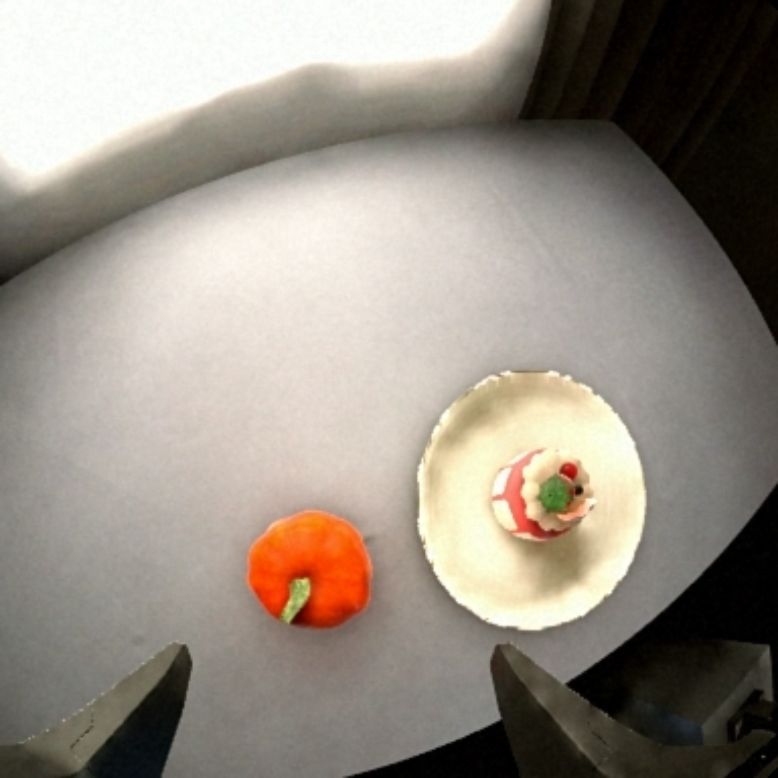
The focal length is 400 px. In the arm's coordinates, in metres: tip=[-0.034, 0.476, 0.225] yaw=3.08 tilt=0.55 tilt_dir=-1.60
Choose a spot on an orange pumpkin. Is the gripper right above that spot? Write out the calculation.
Orange pumpkin: pixel (306, 582)
Where the gripper would land: (345, 596)
Error right in the image ≈ -0.022 m
Error up in the image ≈ 0.009 m
Image right, in the arm's axes = (cos(yaw), sin(yaw)) = (cos(3.08), sin(3.08)) = (-0.998, 0.062)
Image up, in the arm's axes = (-sin(yaw), cos(yaw)) = (-0.062, -0.998)
Move = error right × image right + error up × image up = -0.022 × (-0.998, 0.062) + 0.009 × (-0.062, -0.998) = (0.021, -0.010) m
Target = tip + move = (-0.034, 0.476) + (0.021, -0.010) = (-0.013, 0.466) m
Distance to move = √(0.021² + (-0.010)²) = 0.023 m
Lined up (within 0.02 m)? 0.023 ≥ 0.02, so no
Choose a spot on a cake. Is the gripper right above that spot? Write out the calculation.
Cake: pixel (531, 509)
Where the gripper would land: (345, 596)
Error right in the image ≈ 0.120 m
Error up in the image ≈ 0.046 m
Image right, in the arm's axes = (cos(yaw), sin(yaw)) = (cos(3.08), sin(3.08)) = (-0.998, 0.062)
Image up, in the arm's axes = (-sin(yaw), cos(yaw)) = (-0.062, -0.998)
Move = error right × image right + error up × image up = 0.120 × (-0.998, 0.062) + 0.046 × (-0.062, -0.998) = (-0.123, -0.038) m
Target = tip + move = (-0.034, 0.476) + (-0.123, -0.038) = (-0.157, 0.438) m
Distance to move = √((-0.123)² + (-0.038)²) = 0.129 m
Lined up (within 0.02 m)? 0.129 ≥ 0.02, so no
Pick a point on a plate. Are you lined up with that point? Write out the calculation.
Plate: pixel (456, 450)
Where the gripper would land: (345, 596)
Error right in the image ≈ 0.084 m
Error up in the image ≈ 0.097 m
Image right, in the arm's axes = (cos(yaw), sin(yaw)) = (cos(3.08), sin(3.08)) = (-0.998, 0.062)
Image up, in the arm's axes = (-sin(yaw), cos(yaw)) = (-0.062, -0.998)
Move = error right × image right + error up × image up = 0.084 × (-0.998, 0.062) + 0.097 × (-0.062, -0.998) = (-0.090, -0.092) m
Target = tip + move = (-0.034, 0.476) + (-0.090, -0.092) = (-0.124, 0.384) m
Distance to move = √((-0.090)² + (-0.092)²) = 0.129 m
Lined up (within 0.02 m)? 0.129 ≥ 0.02, so no
